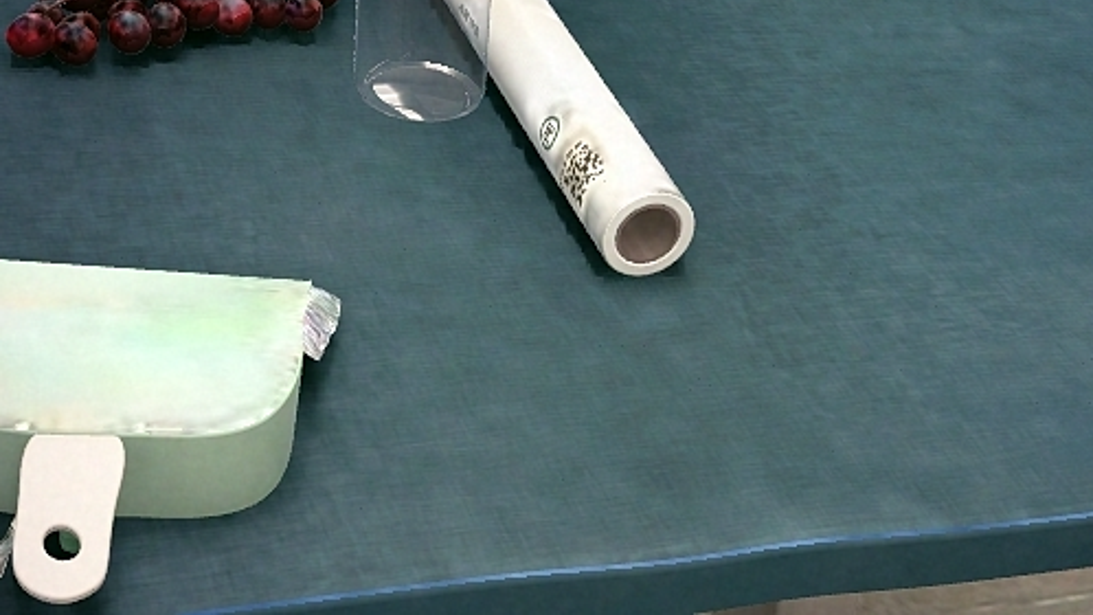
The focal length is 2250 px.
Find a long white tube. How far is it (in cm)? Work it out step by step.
Position in the image: (622, 209)
Opposite edges: (527, 135), (605, 83)
Size in pixels = √((605 - 527)² + (135 - 83)²) = 94 px
Real size ≈ 3.9 cm
Distance from the camera = focal length × real size / size in pixels = 2250 × 3.9 / 94 = 93.4 cm
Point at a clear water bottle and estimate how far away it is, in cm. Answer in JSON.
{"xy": [444, 62], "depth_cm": 94.1}
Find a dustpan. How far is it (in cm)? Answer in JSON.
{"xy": [213, 429], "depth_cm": 70.6}
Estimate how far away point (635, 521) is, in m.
0.754
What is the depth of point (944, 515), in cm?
78.2
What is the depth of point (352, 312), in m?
0.831
